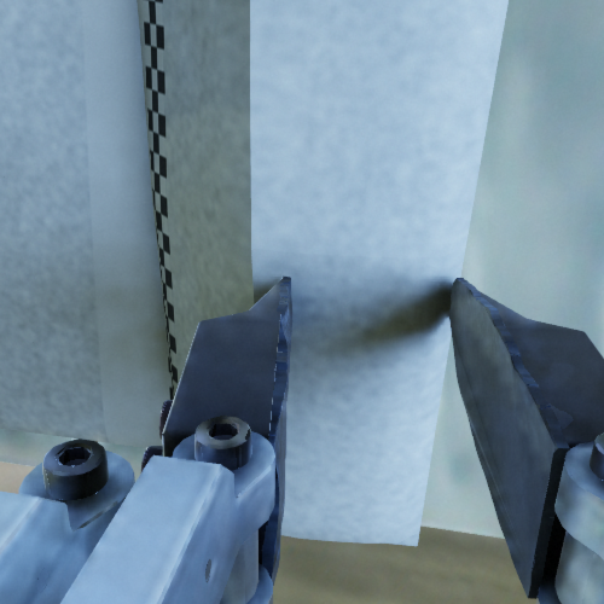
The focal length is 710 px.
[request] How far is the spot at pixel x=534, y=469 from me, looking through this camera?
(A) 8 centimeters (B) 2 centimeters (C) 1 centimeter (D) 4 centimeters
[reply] (A) 8 centimeters
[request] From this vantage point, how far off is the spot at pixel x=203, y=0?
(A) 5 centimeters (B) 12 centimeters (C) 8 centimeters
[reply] (B) 12 centimeters
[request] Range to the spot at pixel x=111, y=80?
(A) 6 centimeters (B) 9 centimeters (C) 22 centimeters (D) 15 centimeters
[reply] (D) 15 centimeters
